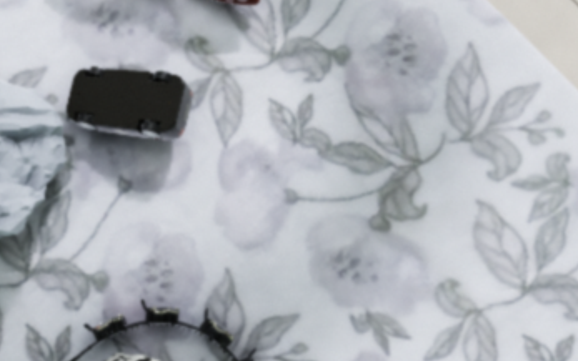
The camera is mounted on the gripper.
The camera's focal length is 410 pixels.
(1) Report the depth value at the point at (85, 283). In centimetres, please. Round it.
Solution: ~22 centimeters
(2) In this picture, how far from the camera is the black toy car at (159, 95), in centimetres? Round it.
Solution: ~22 centimeters
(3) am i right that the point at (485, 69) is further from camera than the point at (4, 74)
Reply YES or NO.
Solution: YES
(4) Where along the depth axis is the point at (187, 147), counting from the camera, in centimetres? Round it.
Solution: ~25 centimeters
